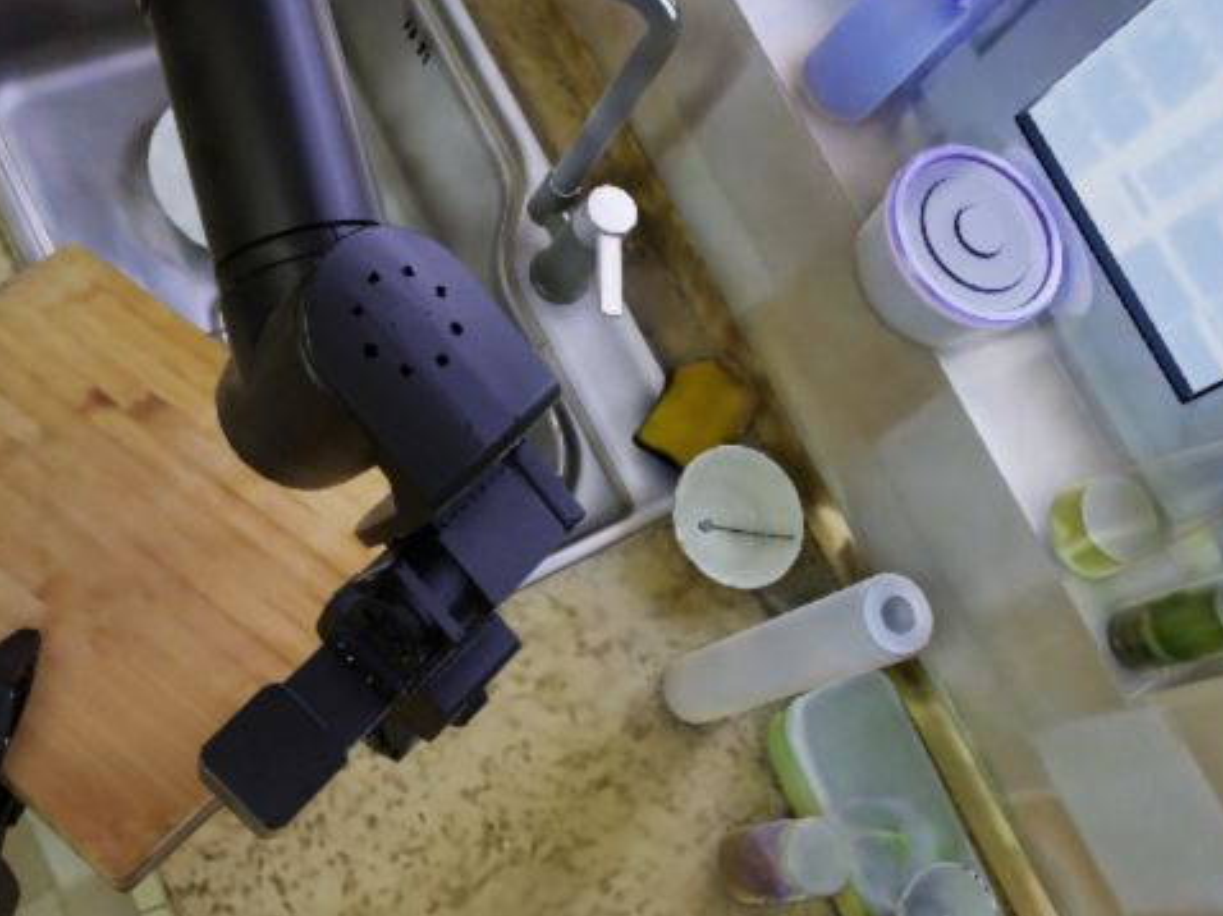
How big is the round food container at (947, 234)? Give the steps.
True size ≈ 14.2 cm
Edge pixels: (905, 339), (1017, 171)
Size in the image = √((1017 - 905)² + (339 - 171)²) = 202 px
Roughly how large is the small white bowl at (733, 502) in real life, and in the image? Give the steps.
True size ≈ 11.5 cm
Edge pixels: (738, 445), (738, 587)
Size in the image = 587 - 445 = 142 px
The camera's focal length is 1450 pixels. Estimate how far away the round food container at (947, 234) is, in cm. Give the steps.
Depth = focal length × true size / size in the image = 1450 × 14.2 / 202 = 101.9 cm
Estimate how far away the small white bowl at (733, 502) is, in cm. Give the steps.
Depth = focal length × true size / size in the image = 1450 × 11.5 / 142 = 117.4 cm
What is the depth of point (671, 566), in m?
1.178
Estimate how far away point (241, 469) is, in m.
0.911
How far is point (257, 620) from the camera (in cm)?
83.7
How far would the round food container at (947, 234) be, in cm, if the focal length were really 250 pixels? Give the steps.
Depth = focal length × true size / size in the image = 250 × 14.2 / 202 = 17.6 cm
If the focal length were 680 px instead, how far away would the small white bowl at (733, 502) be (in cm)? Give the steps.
Depth = focal length × true size / size in the image = 680 × 11.5 / 142 = 55.1 cm
